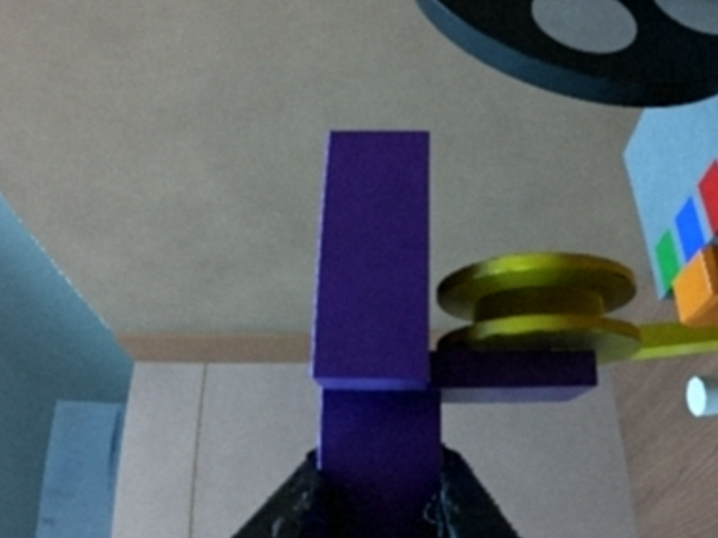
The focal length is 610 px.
Q: Is the spot at (550, 80) nearer than 6 cm to the camera or not?
1. No
2. Yes
A: 1.
Q: Tell me how far into the scene the purple branching block at (381, 406) sits, measured from the camera.
1. 4 cm
2. 9 cm
3. 2 cm
A: 2.
Q: Can you tell me which is farther away, the spot at (239, 144) or the spot at (556, 377)?
1. the spot at (556, 377)
2. the spot at (239, 144)
A: 2.
Q: Given the spot at (389, 40) and the spot at (194, 211), return the one farther from the camera.
1. the spot at (194, 211)
2. the spot at (389, 40)
A: 1.
Q: Say which is nearer to the lens: the spot at (573, 211) or the spot at (131, 451).
1. the spot at (573, 211)
2. the spot at (131, 451)
A: 1.
Q: If you stretched a string from the spot at (131, 451) straight to the purple branching block at (381, 406), how long would it be?
1. 93 cm
2. 185 cm
3. 365 cm
A: 1.
